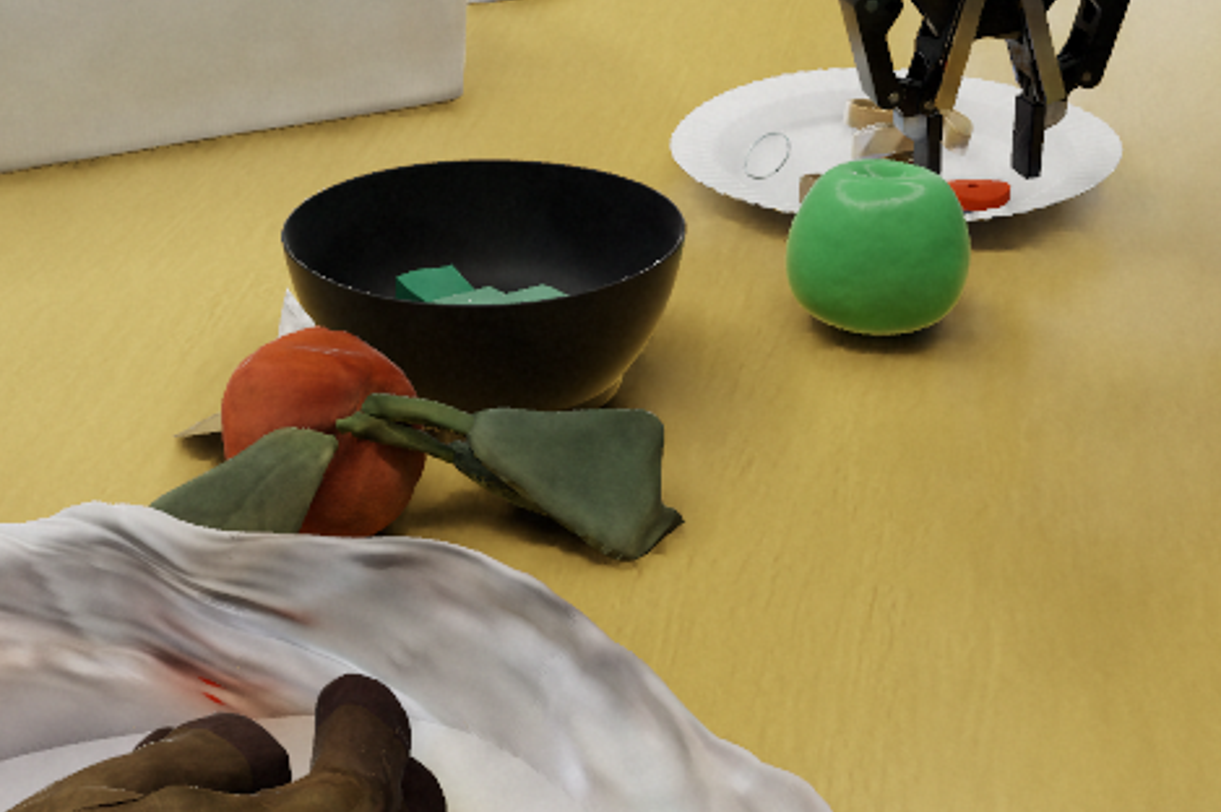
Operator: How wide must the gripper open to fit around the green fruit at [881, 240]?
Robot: roughly 7.8 centimeters
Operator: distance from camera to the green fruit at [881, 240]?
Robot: roughly 100.0 centimeters
